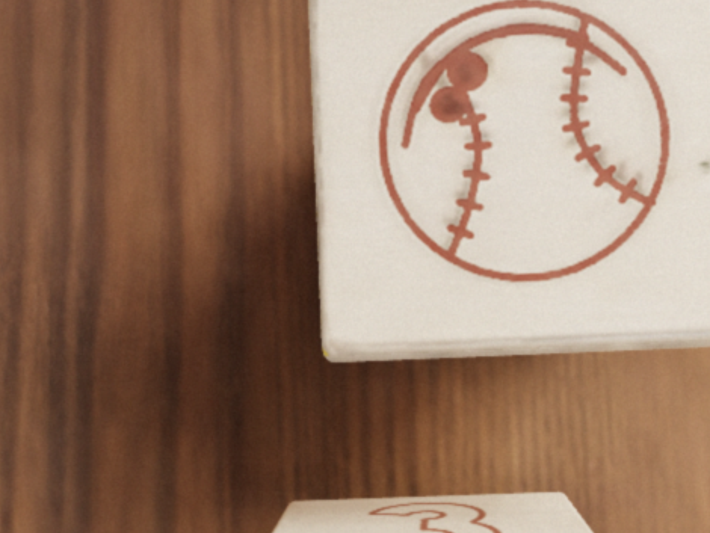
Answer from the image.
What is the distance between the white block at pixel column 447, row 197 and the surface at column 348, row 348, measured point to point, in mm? 13 mm
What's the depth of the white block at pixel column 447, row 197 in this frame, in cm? 7.0 cm
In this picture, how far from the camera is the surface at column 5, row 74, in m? 0.136 m
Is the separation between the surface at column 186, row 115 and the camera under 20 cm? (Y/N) Y
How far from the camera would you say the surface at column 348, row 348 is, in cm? 7.1 cm
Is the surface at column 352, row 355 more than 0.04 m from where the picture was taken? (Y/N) Y
